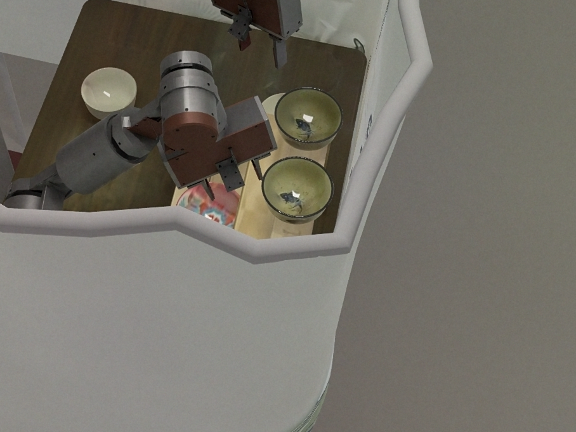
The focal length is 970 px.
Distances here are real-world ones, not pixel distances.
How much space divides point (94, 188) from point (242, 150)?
21.0 cm

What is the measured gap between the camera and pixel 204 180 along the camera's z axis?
1392mm

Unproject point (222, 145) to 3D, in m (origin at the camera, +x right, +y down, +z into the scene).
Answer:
(-0.088, -0.095, 1.306)

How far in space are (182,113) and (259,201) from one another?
0.55 m

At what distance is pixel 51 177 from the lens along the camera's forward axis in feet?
4.23

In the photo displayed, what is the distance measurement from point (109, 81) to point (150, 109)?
802 millimetres

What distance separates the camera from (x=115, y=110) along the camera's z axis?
1.86 m

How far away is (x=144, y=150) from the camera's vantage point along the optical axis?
1204 millimetres

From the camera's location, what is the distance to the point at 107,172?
1230 millimetres

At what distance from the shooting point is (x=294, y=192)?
62.10 inches

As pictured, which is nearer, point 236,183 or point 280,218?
point 236,183

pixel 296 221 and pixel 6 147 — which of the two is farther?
pixel 6 147

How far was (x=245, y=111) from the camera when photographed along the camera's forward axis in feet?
4.28

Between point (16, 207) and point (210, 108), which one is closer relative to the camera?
point (210, 108)

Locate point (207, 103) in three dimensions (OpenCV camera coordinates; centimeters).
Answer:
(-9.3, -13.1, 112.9)

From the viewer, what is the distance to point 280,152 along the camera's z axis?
170.2 cm

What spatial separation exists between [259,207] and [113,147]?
1.561 ft
